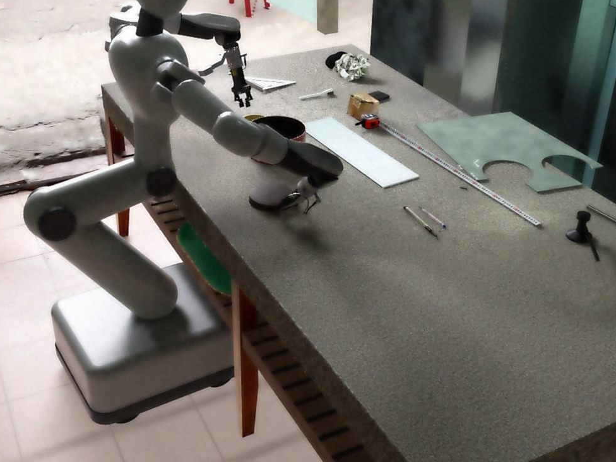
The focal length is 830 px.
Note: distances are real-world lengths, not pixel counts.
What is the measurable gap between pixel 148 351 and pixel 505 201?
4.155 feet

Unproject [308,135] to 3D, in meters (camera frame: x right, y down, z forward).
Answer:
(0.004, -0.355, 3.066)

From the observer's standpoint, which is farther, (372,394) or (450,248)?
(450,248)

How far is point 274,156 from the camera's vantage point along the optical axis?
7.196 feet

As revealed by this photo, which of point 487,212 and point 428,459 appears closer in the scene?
point 428,459

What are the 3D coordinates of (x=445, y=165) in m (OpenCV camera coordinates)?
(0.478, -0.229, 2.858)

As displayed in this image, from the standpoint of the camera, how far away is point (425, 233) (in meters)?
2.50

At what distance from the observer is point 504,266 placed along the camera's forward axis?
2358 millimetres

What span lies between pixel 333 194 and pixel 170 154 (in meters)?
0.54

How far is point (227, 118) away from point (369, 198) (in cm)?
73.0

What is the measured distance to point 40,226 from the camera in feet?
8.12

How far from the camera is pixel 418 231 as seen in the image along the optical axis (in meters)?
2.50

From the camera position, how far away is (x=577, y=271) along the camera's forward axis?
2340 mm

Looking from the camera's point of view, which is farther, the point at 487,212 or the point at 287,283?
the point at 487,212

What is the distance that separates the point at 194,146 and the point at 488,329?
1.34 m

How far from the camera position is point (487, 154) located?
9.652 ft

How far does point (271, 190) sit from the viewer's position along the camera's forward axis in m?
2.66

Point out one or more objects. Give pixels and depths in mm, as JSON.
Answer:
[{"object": "white rectangular panel", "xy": [368, 161], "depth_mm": 2881}, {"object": "crumpled paper", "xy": [349, 67], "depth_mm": 3527}, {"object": "small cardboard box", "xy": [366, 101], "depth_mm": 3145}, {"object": "dark flared-base knob", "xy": [581, 234], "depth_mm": 2472}, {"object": "pale grey-green sheet", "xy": [510, 130], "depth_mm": 3123}]
